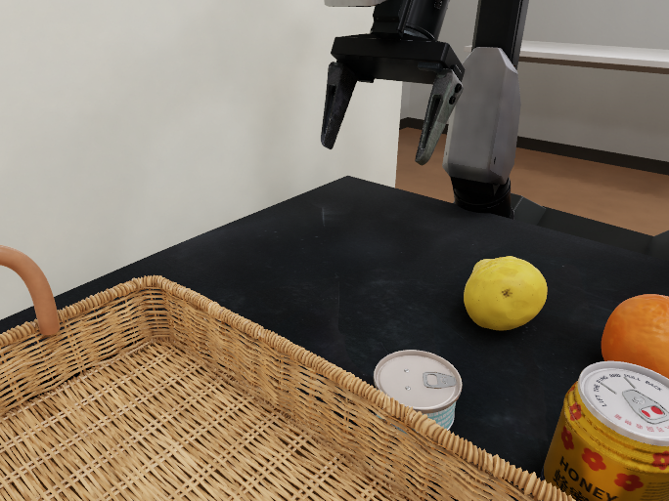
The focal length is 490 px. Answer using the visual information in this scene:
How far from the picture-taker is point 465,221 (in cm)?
67.0

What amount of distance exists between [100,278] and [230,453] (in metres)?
0.29

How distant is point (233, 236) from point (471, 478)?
437 mm

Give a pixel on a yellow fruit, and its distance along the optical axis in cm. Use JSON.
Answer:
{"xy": [499, 303], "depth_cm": 41.4}

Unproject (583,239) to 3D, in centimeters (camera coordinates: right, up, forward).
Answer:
(31.5, 1.3, 62.2)

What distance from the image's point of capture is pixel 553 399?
0.37 meters

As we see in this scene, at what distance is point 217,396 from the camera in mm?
364

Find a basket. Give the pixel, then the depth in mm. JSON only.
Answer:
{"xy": [115, 450], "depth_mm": 323}

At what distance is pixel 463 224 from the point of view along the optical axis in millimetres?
662

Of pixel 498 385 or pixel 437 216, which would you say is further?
pixel 437 216

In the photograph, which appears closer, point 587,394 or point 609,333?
point 587,394

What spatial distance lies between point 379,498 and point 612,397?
143 mm

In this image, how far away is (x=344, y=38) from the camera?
42.8 centimetres

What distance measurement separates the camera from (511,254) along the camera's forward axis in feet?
1.92

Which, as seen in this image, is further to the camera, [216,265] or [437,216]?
[437,216]

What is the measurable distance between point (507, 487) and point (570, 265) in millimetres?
383

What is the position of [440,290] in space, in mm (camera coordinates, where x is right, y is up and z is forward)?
(110, -42, 511)

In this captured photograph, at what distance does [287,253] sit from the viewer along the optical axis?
582 millimetres

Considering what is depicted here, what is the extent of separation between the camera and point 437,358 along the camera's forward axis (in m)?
0.37
